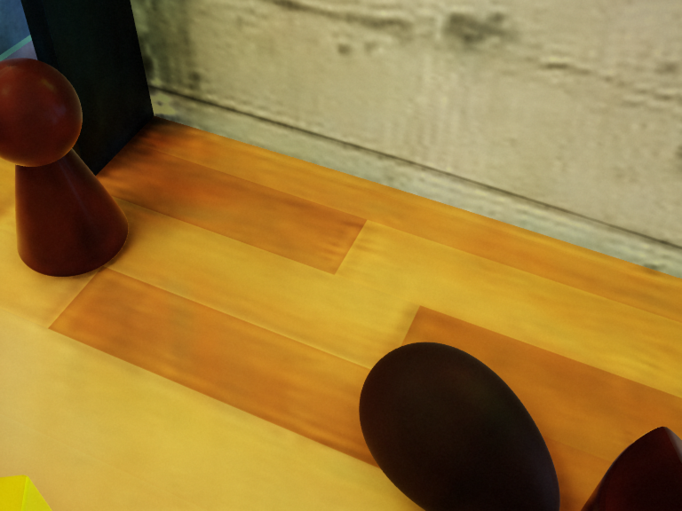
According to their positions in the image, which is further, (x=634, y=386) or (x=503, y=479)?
(x=634, y=386)

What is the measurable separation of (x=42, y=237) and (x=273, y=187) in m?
0.086

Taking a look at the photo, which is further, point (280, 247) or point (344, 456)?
point (280, 247)

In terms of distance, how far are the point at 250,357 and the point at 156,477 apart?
46 mm

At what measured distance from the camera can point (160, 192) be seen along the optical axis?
27.8cm

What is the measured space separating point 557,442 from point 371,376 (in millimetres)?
63

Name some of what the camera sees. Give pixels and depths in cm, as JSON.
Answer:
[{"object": "dark brown egg", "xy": [431, 406], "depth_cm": 17.5}]

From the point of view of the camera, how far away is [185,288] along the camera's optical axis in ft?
0.812

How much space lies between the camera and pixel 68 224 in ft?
0.780

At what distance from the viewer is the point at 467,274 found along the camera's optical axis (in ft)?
0.834

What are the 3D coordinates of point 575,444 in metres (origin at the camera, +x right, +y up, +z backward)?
(0.069, -0.055, -0.212)

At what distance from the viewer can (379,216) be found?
0.272 metres

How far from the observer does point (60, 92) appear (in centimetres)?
21.2

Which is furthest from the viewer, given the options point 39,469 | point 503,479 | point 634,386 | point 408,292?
point 408,292

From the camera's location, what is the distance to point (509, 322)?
24.1 centimetres

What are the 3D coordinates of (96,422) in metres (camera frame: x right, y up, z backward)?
(-0.072, -0.049, -0.214)

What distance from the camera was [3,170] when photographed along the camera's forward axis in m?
0.285

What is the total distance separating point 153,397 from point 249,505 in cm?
4.6
